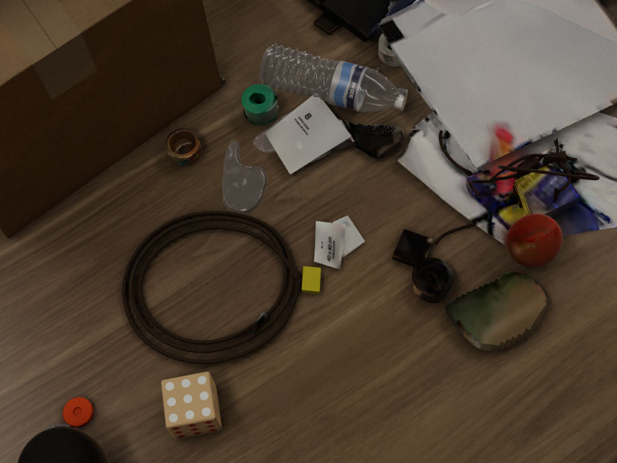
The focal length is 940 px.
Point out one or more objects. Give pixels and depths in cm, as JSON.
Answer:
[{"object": "clear plastic water bottle", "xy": [279, 64], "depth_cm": 126.6}, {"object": "translucent grey blob", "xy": [240, 185], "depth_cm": 124.7}, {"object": "white paper booklet", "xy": [327, 132], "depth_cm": 126.6}, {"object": "coiled brown cable", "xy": [255, 330], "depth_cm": 115.1}]

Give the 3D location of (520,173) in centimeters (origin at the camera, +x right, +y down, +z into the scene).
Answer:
(27.6, -7.5, 122.5)

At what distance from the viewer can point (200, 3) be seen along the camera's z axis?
1.16 meters

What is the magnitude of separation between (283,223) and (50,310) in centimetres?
31.7

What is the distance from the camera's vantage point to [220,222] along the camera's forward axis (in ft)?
4.06

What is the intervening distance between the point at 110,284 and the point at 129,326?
0.213 feet

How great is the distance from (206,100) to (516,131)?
42.8 cm

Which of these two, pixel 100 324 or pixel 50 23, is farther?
pixel 100 324

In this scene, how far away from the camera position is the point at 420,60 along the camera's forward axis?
1.28 metres

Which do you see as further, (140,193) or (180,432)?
(140,193)

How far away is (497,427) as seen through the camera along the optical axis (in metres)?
1.10

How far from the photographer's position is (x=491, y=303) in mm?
1143

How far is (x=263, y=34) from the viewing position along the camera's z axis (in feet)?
4.48

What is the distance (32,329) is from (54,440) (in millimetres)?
209

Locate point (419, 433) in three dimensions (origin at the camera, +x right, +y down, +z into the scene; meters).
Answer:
(0.130, 0.237, 1.106)

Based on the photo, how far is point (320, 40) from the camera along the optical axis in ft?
4.45

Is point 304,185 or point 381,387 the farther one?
point 304,185

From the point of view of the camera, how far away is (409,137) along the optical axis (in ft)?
4.20
